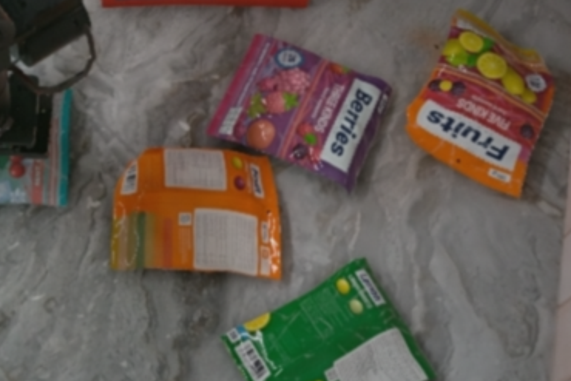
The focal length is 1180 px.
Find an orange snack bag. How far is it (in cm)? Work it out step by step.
Location: (158, 218)
Edge pixels: (114, 205), (279, 216)
Apparent size = sqrt((279 - 114)^2 + (216 - 205)^2) = 165 px
Real size ≈ 15.2 cm
Distance from the camera = focal length * real size / apparent size = 1180 * 15.2 / 165 = 108.7 cm
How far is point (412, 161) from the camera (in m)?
1.126
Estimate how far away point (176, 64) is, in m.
1.158
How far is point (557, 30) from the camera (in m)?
1.193
